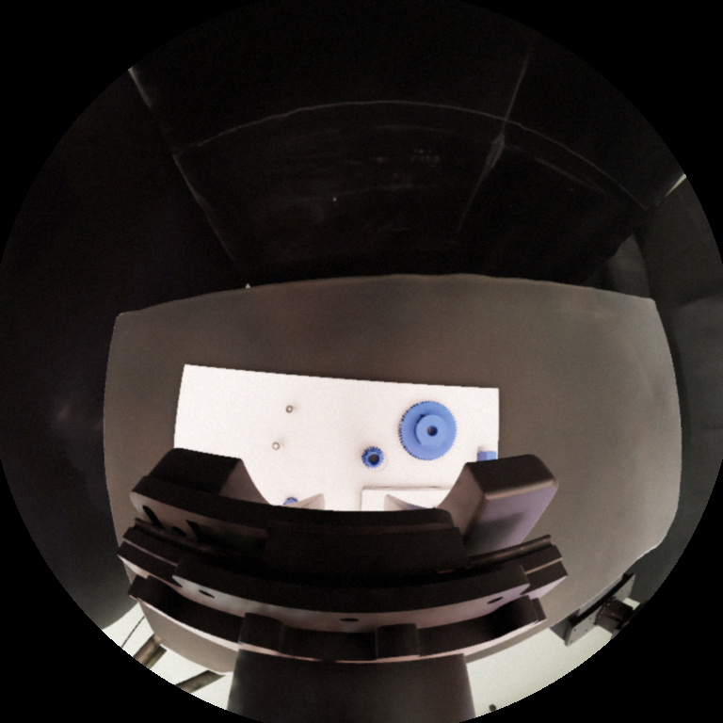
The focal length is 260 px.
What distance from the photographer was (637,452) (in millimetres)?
253

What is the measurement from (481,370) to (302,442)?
21.9cm

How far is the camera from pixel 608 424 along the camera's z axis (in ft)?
0.878

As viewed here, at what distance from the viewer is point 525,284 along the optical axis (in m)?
0.316

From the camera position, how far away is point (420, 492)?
23.0 centimetres

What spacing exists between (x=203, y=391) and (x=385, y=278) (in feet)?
0.856

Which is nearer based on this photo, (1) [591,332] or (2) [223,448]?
(2) [223,448]

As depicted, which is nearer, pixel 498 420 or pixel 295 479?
pixel 295 479

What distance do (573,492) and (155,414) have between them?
22.94 inches

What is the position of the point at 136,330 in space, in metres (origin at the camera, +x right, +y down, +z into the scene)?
(-0.332, -0.045, 0.278)

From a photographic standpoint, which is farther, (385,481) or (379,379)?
(379,379)

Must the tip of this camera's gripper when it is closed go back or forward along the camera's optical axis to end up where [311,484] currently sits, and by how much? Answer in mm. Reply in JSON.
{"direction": "forward", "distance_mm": 101}

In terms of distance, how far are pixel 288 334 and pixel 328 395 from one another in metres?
0.086

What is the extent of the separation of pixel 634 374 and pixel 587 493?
0.257 meters

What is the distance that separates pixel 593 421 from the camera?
0.883ft

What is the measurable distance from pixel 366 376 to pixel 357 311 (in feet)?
0.254

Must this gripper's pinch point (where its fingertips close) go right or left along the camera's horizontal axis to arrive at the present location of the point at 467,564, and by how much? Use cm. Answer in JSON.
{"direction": "right", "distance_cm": 1.9}

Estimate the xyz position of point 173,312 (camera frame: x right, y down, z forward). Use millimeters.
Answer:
(-264, -69, 291)

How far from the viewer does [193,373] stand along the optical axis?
0.269 meters

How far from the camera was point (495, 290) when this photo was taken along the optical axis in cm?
30.8

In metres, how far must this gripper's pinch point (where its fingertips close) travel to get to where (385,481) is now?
0.115

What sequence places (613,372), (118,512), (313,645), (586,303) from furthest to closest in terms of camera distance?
(586,303) > (613,372) > (118,512) > (313,645)

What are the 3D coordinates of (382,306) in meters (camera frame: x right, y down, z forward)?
(0.025, -0.065, 0.301)

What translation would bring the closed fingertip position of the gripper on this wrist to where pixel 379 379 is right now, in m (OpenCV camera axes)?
(0.024, -0.064, 0.137)

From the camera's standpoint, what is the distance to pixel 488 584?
21 mm

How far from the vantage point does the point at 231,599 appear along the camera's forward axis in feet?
0.066

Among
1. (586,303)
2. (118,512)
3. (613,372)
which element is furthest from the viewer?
(586,303)
